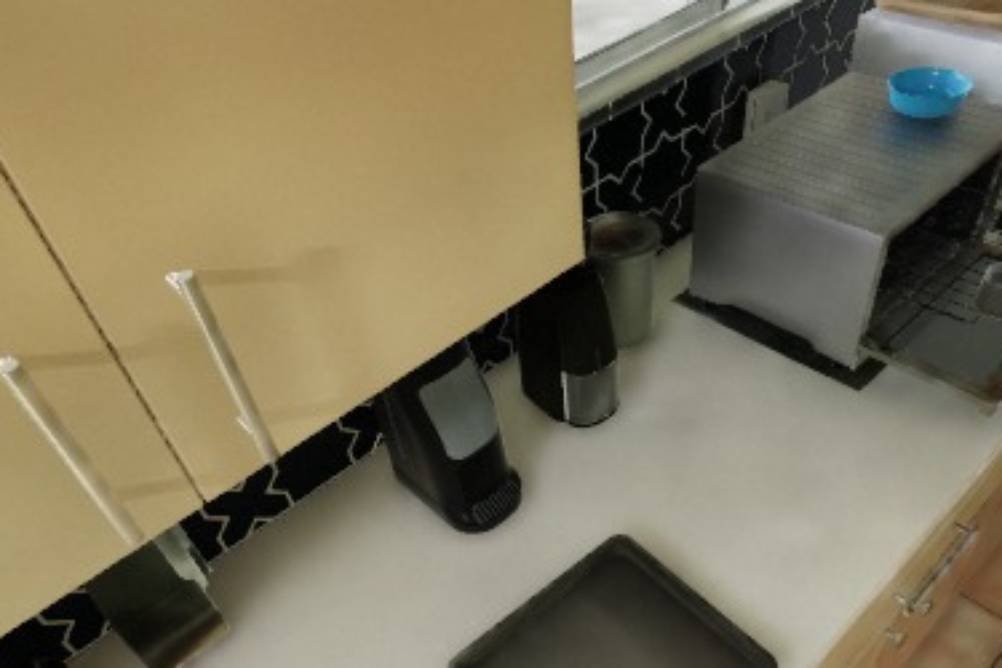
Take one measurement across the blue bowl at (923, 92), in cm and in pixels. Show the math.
Physical size: about 12.5 cm
Edges: (889, 92), (969, 92)
Size in the image = 969 - 889 = 80 px
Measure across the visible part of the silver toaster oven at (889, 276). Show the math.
Physical size: about 41.3 cm
Edges: (865, 387), (926, 117)
Size in the image = sqrt((926 - 865)^2 + (387 - 117)^2) = 277 px
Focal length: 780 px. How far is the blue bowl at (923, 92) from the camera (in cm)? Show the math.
Depth = focal length * physical size / size in the image = 780 * 12.5 / 80 = 121.9 cm
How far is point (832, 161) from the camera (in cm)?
112.3
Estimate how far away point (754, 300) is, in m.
1.212
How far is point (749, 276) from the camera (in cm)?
119.3
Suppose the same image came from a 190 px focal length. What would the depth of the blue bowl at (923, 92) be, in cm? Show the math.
Depth = focal length * physical size / size in the image = 190 * 12.5 / 80 = 29.7 cm
